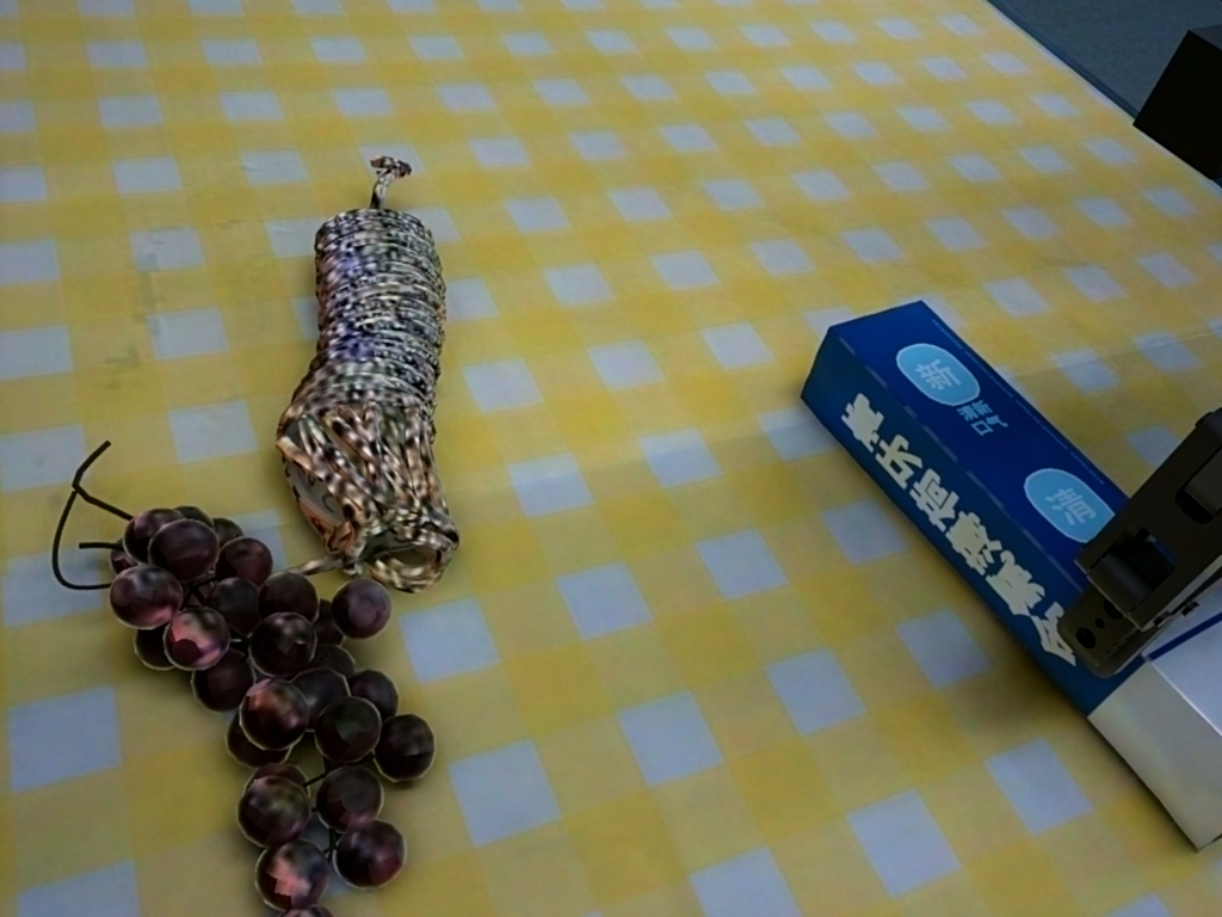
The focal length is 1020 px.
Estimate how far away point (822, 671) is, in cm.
35.1
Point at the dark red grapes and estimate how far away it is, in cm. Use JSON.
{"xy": [309, 653], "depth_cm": 28.7}
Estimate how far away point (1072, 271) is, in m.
0.546
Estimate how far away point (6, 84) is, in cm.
49.4
